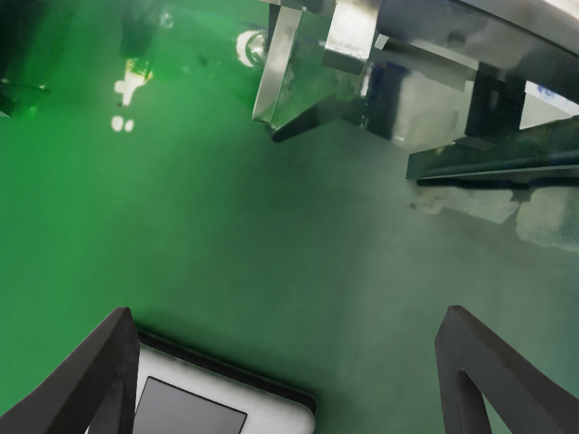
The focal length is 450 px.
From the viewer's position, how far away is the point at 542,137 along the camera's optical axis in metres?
0.473

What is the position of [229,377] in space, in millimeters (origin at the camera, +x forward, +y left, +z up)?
(856, 119, -322)

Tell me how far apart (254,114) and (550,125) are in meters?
0.452

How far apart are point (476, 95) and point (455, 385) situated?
1.962 feet

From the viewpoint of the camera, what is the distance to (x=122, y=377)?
86mm

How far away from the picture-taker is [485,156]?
626 mm

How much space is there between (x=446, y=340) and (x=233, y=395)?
754 mm

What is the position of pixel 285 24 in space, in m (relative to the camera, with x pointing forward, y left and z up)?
(0.745, 0.003, 0.341)

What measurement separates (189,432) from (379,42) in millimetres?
963

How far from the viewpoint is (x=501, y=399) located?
0.234 ft

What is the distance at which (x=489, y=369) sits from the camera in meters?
0.077

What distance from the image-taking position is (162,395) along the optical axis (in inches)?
29.59

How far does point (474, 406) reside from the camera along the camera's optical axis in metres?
0.088

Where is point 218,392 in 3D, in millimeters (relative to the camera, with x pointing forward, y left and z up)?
(772, 128, -322)

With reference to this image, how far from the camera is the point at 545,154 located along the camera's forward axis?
1.516 ft

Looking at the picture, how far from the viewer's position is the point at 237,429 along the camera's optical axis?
2.477 feet
